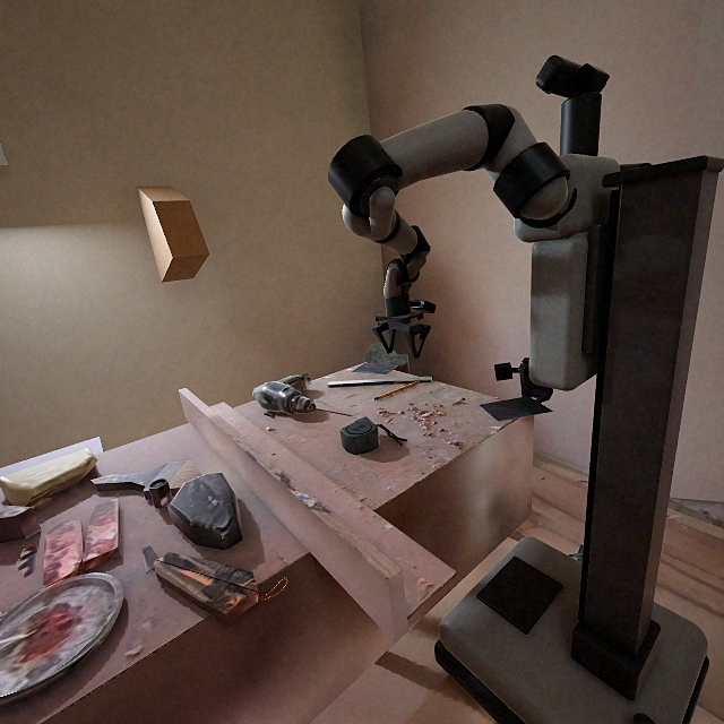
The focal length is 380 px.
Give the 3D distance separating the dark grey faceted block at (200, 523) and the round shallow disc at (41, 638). Around 19.4 centimeters
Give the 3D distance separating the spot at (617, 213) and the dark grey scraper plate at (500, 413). Around 43.4 centimeters
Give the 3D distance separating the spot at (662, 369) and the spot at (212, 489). Around 75.4 centimeters
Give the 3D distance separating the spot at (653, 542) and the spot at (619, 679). Around 33.3 centimeters
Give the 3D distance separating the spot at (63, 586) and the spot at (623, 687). Around 105.4 centimeters
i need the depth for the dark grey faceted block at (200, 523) Around 54.1 centimeters
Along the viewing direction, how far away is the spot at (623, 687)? Around 78.9 centimeters
